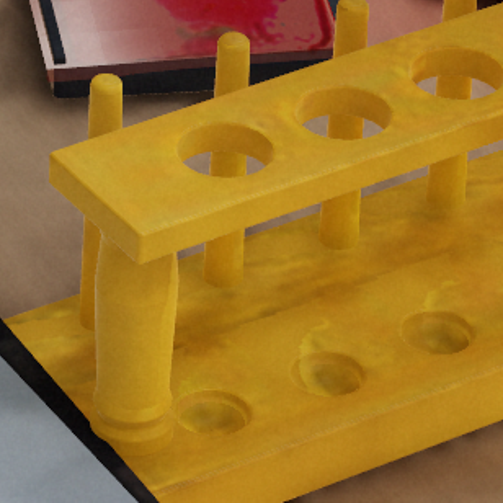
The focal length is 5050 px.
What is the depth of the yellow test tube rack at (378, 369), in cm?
115.8
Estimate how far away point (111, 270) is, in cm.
111.7
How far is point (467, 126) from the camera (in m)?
1.127
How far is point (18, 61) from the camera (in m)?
1.311
